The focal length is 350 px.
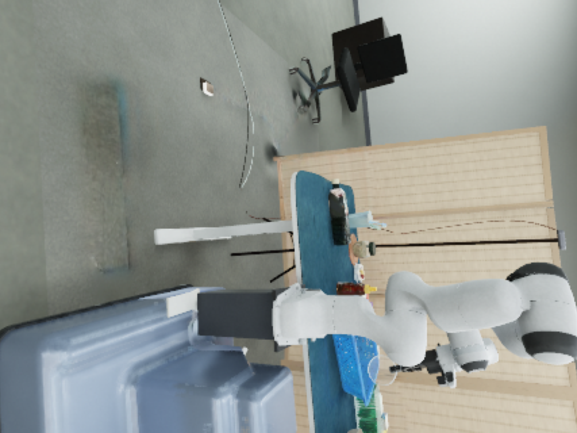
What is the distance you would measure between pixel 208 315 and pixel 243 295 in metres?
0.16

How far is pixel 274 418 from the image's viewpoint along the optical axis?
0.92m

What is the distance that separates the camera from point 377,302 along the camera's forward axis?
2.33 meters

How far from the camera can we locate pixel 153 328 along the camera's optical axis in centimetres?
105.3

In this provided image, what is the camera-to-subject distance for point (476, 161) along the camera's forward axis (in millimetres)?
2092

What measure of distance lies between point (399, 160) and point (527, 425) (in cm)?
165.4

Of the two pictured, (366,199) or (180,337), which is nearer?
(180,337)

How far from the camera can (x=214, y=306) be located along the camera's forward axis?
3.865ft

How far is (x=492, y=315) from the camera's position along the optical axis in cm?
73.9

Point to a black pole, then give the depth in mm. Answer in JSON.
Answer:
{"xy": [560, 234], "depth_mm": 1562}

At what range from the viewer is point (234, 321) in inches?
44.71

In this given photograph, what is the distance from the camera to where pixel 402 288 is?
3.097 ft

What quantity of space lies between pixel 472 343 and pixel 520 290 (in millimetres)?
375

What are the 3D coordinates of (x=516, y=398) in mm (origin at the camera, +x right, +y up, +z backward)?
(1263, -1005, -1910)

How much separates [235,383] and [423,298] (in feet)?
1.74

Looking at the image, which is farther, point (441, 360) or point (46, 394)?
point (441, 360)

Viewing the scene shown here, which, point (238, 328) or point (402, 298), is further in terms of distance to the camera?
point (238, 328)

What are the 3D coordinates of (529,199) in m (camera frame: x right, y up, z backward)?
(1.383, 0.097, -1.984)
